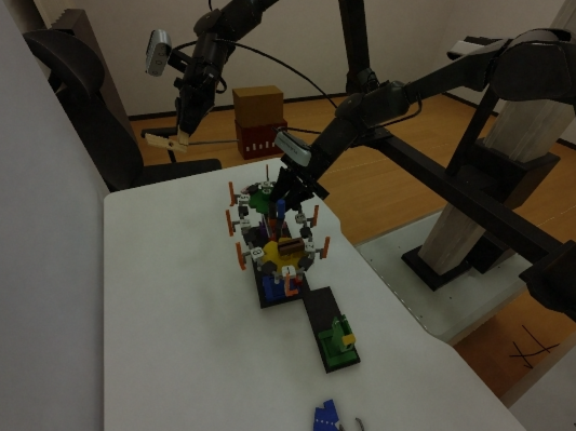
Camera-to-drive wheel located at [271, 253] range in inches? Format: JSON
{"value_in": 18.3}
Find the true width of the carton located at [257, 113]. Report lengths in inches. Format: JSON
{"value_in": 15.6}
